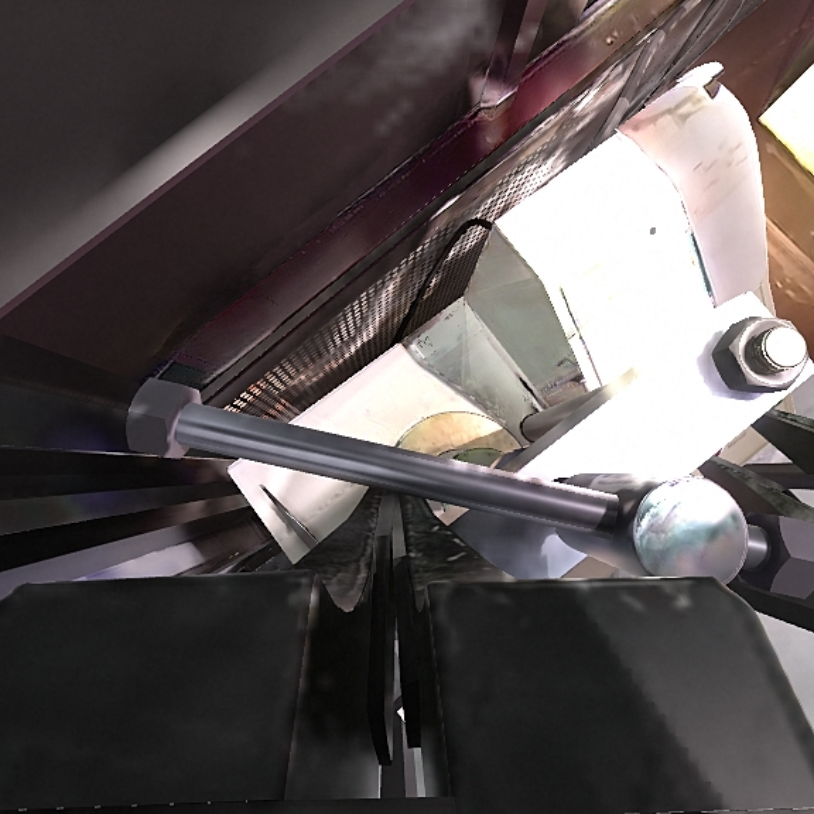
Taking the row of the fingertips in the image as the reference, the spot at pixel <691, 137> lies above it.
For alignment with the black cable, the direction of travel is right.
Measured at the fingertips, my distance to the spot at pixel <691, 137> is 14.1 in.
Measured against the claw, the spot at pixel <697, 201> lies right.
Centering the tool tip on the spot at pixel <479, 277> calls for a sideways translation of 2.9 in right.
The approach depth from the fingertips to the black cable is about 13.7 in.
